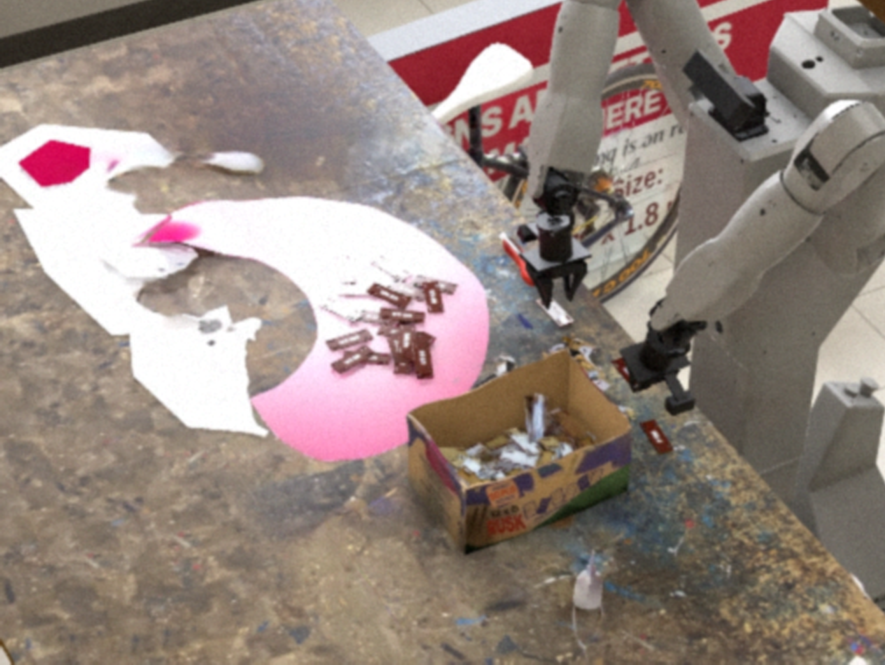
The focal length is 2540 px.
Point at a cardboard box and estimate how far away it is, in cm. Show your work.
Location: (545, 485)
Edge pixels: (417, 492), (622, 410)
Size in the image = √((622 - 417)² + (492 - 410)²) = 221 px
Actual size ≈ 35.4 cm
Depth = focal length · actual size / size in the image = 2540 · 35.4 / 221 = 406.9 cm
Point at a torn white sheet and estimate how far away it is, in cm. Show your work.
Location: (79, 237)
Edge pixels: (31, 244), (166, 216)
Size in the image = √((166 - 31)² + (244 - 216)²) = 138 px
Actual size ≈ 24.8 cm
Depth = focal length · actual size / size in the image = 2540 · 24.8 / 138 = 456.5 cm
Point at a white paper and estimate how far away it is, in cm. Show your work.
Location: (219, 399)
Edge pixels: (136, 378), (247, 371)
Size in the image = √((247 - 136)² + (378 - 371)²) = 111 px
Actual size ≈ 18.5 cm
Depth = focal length · actual size / size in the image = 2540 · 18.5 / 111 = 423.3 cm
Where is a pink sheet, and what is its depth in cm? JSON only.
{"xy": [314, 406], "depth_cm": 426.6}
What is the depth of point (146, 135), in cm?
483.9
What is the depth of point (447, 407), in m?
4.095
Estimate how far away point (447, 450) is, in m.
4.117
